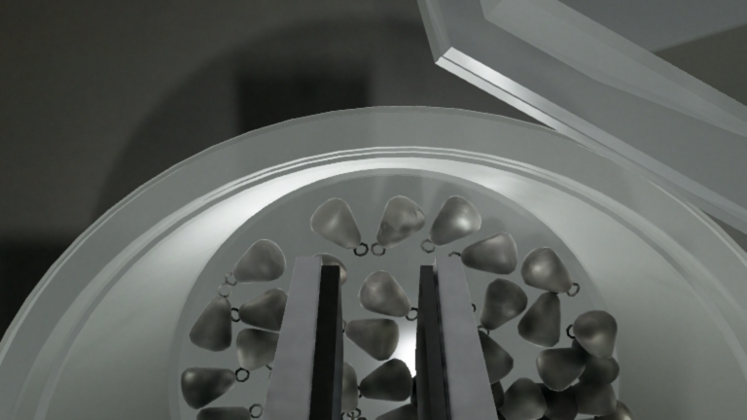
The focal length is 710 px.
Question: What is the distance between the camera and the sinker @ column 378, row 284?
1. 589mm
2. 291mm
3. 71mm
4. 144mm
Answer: 4.

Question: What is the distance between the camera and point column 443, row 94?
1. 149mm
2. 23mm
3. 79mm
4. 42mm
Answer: 1.

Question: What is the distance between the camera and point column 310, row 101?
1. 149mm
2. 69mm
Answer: 1.

